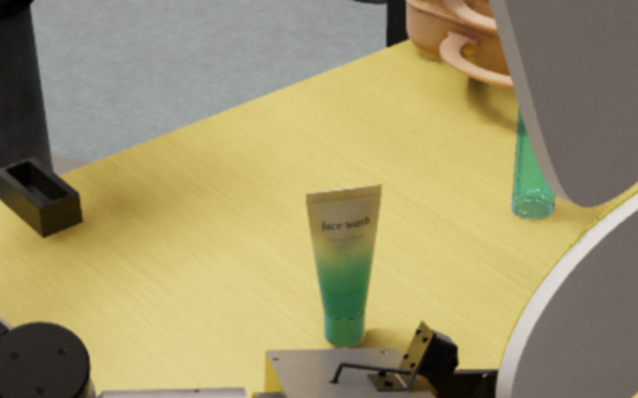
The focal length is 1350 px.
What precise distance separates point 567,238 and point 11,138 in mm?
789

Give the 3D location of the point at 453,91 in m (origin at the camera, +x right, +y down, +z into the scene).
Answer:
(0.129, -0.103, 1.294)

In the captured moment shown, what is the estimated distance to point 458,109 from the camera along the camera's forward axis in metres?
1.26

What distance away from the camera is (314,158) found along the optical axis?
1.19 metres

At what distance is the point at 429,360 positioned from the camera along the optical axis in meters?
0.76

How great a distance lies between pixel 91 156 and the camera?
2.64 m

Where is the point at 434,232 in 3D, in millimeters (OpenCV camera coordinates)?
(93, 27, 1095)

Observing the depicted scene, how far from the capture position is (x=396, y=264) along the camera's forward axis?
1.06 meters

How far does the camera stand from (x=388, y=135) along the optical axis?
4.022 ft

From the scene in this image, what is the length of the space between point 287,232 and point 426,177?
0.14 metres

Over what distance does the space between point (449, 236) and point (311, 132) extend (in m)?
0.20

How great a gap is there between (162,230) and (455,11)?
0.33 metres

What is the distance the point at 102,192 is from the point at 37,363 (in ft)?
1.60

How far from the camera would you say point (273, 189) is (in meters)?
1.15

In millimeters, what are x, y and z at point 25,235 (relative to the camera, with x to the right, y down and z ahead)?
(-239, 30, 1098)

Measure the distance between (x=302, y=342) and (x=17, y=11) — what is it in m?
0.73

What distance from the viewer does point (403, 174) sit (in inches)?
46.03

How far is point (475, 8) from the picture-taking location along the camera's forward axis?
1.27 metres
